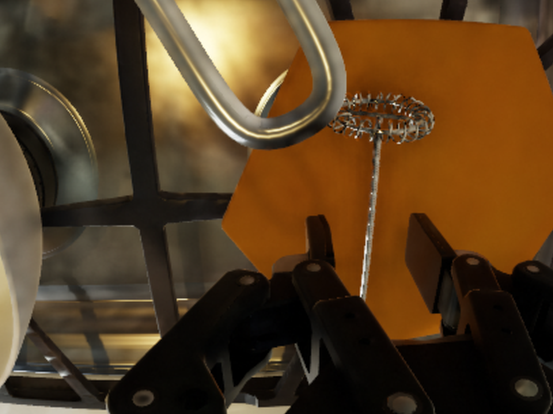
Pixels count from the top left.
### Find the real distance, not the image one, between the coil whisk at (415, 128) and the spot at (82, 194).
Just about 0.213 m.

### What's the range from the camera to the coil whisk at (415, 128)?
About 0.152 m.

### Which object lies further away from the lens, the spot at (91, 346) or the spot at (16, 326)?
It would be the spot at (91, 346).

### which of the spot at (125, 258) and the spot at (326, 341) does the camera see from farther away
The spot at (125, 258).

